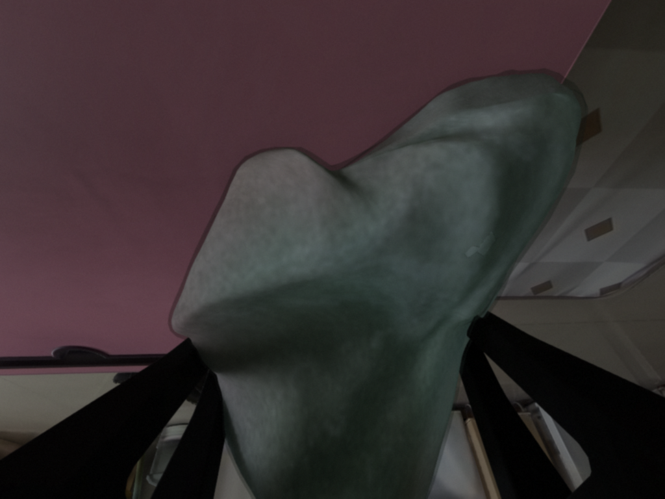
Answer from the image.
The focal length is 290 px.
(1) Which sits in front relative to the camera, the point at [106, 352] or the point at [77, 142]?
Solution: the point at [77, 142]
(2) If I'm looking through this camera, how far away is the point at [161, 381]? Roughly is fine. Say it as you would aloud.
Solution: seven centimetres
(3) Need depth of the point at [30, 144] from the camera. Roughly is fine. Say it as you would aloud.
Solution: twelve centimetres
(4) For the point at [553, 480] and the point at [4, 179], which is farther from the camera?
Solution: the point at [4, 179]
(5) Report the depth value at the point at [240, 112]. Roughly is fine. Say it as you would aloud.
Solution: twelve centimetres
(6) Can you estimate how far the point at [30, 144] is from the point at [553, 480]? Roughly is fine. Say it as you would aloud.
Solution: twenty-two centimetres
